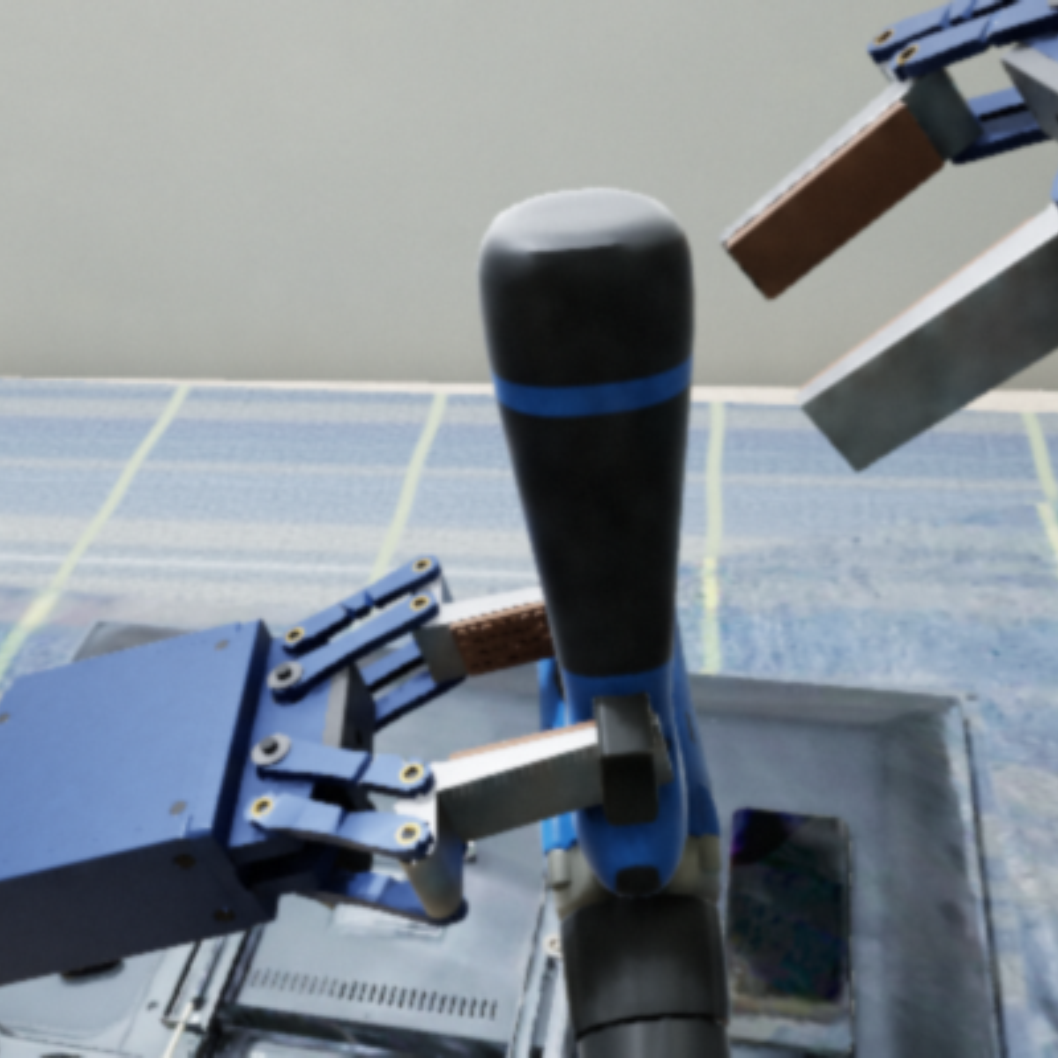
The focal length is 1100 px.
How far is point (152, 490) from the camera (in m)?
1.145
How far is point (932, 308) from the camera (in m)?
0.205
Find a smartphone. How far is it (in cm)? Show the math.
Position in the image: (802, 990)
Opposite edges: (785, 812), (790, 1049)
Span in the image = sqrt((790 - 785)^2 + (1049 - 812)^2) = 237 px
Actual span: about 15.5 cm
Depth = focal length * actual span / span in the image = 1100 * 15.5 / 237 = 71.9 cm
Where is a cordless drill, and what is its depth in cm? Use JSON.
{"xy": [617, 355], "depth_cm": 21.9}
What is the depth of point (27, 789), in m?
0.294
